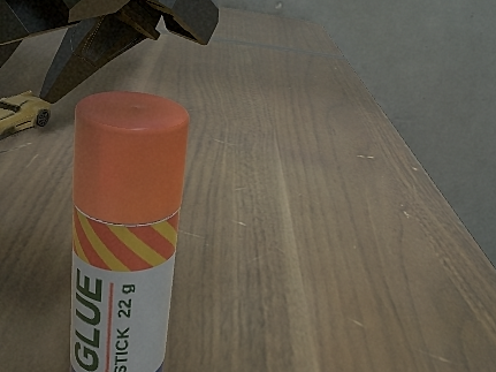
Operator: For a 1 centimetre opening, is the orange glue stick cap narrow enough? Answer yes or no.
Robot: No.
Operator: Distance of the orange glue stick cap from the lens?
Robot: The orange glue stick cap has a depth from the camera of 13.5 centimetres.
